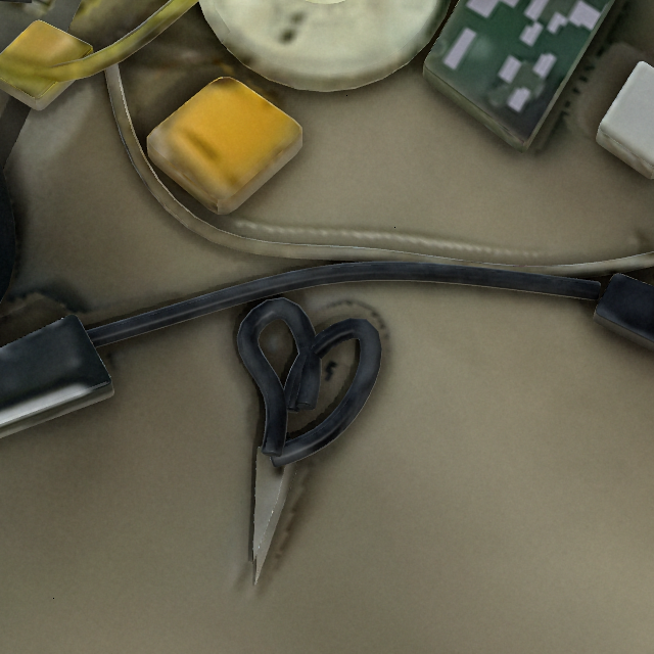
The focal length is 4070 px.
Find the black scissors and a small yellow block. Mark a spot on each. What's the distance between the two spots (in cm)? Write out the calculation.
Black scissors: pixel (273, 486), depth ≈ 165.7 cm
Small yellow block: pixel (232, 158), depth ≈ 167.0 cm
Offset across the image ≈ 13.5 cm
Depth offset = 167.0 − 165.7 = 1.3 cm
Distance = √(offset across the image² + depth offset²) = √(13.5² + 1.3²) = 13.6 cm
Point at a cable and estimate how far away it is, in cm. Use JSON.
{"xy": [267, 247], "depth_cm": 167.9}
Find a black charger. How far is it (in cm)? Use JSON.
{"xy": [5, 393], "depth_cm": 164.9}
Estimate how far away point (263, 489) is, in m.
1.66
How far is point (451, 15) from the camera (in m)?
1.69
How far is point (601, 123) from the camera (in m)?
1.67
